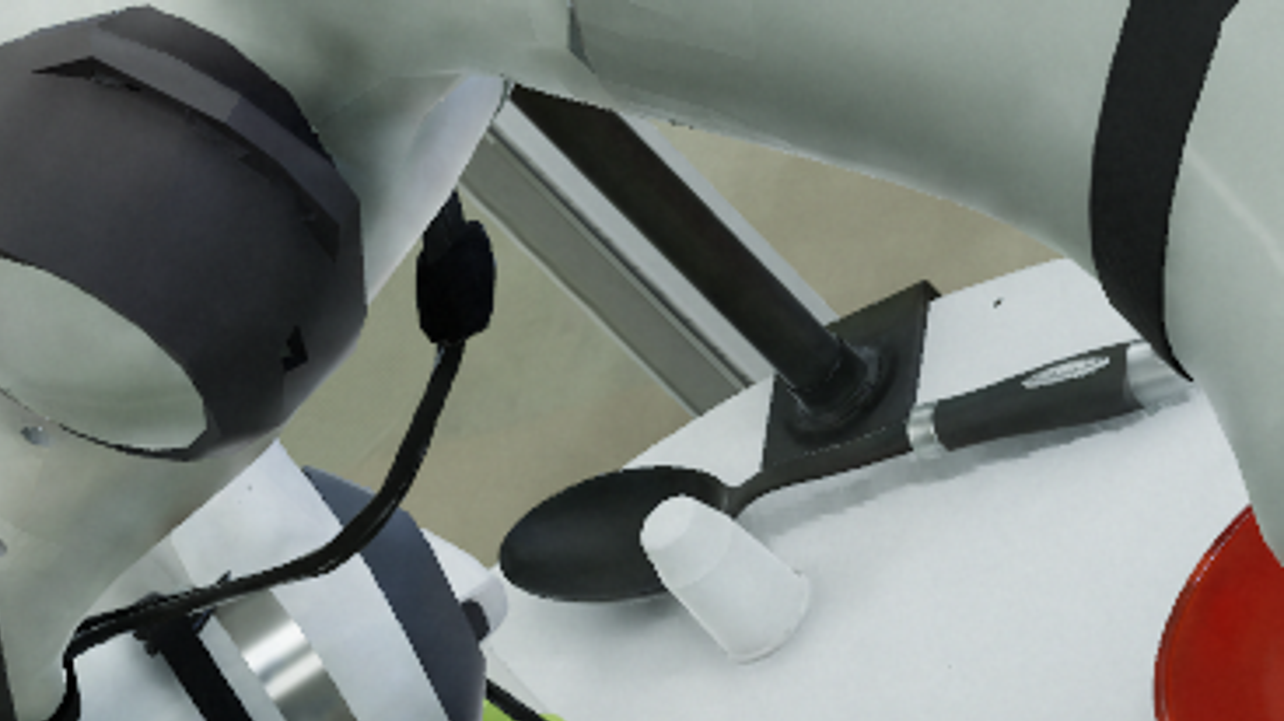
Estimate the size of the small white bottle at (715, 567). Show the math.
Physical size ≈ 7.9 cm
Opposite edges: (656, 507), (788, 640)
Size in the image = √((788 - 656)² + (640 - 507)²) = 187 px
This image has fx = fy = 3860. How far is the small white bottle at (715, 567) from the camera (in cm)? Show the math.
Depth = focal length × physical size / size in the image = 3860 × 7.9 / 187 = 163.1 cm
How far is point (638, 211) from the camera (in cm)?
159.3
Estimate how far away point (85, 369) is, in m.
0.799
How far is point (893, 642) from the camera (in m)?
1.556
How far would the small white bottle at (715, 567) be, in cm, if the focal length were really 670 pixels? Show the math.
Depth = focal length × physical size / size in the image = 670 × 7.9 / 187 = 28.3 cm
